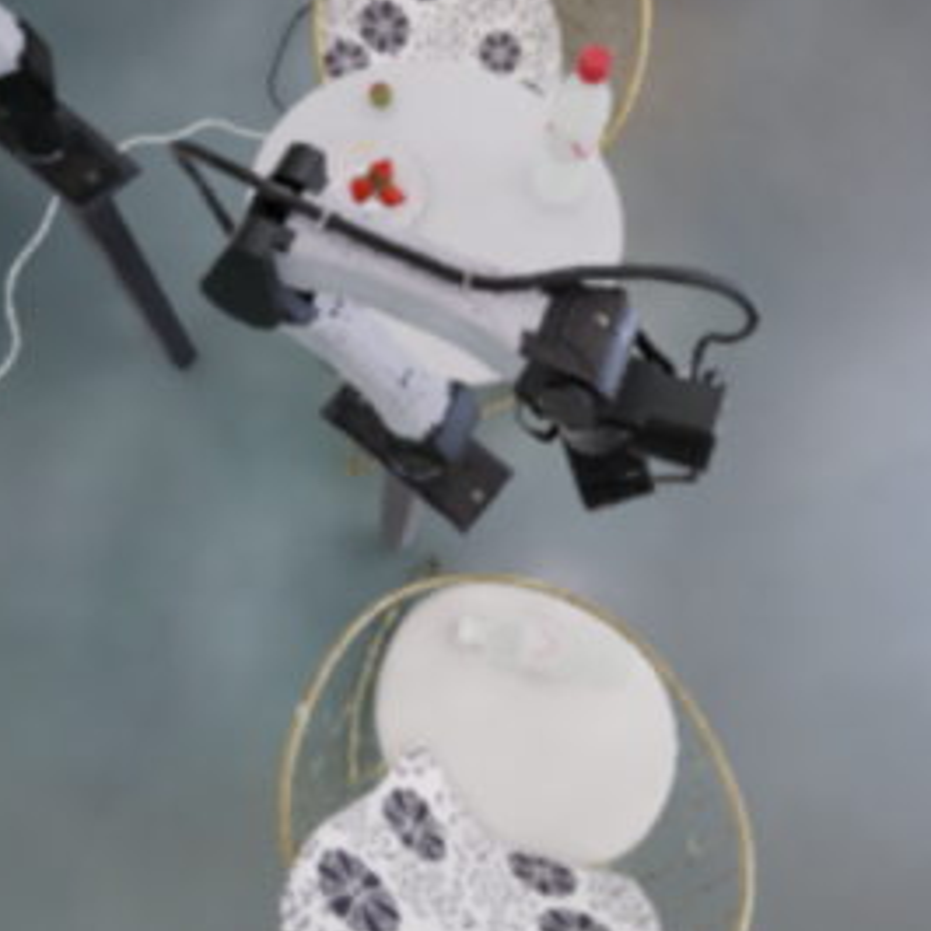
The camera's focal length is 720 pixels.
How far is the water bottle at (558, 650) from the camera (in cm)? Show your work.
Real span ~ 23.4 cm
Edge pixels: (459, 625), (633, 669)
Span in pixels = sqrt((633 - 459)**2 + (669 - 625)**2) = 179 px
Distance = focal length * real span / span in pixels = 720 * 23.4 / 179 = 94.1 cm
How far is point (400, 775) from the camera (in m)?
0.888
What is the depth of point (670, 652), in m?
1.504
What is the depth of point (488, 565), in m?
1.521
